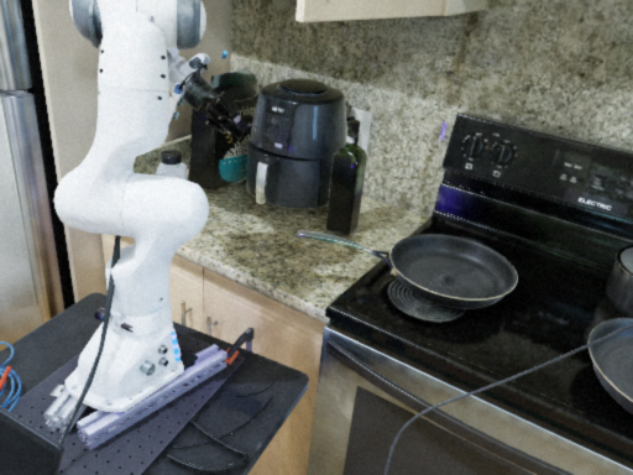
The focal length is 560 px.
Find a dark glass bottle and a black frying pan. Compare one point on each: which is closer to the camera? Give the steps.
Dark glass bottle: at (349, 201), depth ≈ 147.7 cm
Black frying pan: at (450, 267), depth ≈ 129.4 cm
Compare the depths: 129.4 < 147.7
Closer: black frying pan
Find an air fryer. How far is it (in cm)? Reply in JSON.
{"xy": [307, 132], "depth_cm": 151.4}
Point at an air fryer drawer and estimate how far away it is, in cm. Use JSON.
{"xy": [301, 186], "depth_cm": 158.6}
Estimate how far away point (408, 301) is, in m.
1.169
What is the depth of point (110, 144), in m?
0.883
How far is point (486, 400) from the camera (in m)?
1.007
